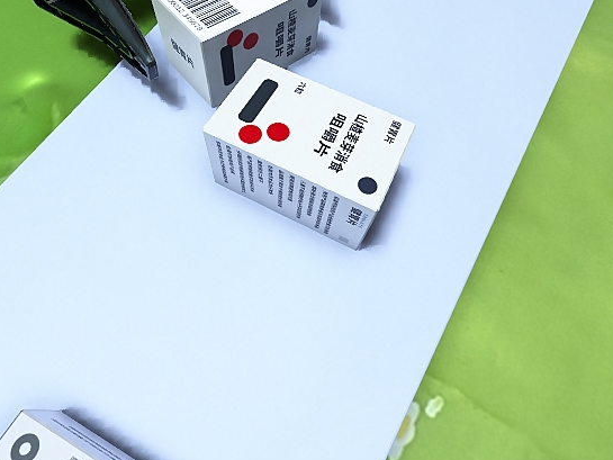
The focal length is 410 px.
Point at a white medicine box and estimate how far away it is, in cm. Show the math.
Pixel: (281, 113)
Edge pixels: (218, 108), (388, 188)
Size in pixels = √((388 - 218)² + (188 - 108)²) = 188 px
Actual size ≈ 6.6 cm
Depth = focal length × actual size / size in pixels = 410 × 6.6 / 188 = 14.4 cm
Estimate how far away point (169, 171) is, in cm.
17.5
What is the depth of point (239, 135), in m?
0.141
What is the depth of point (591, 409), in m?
0.152
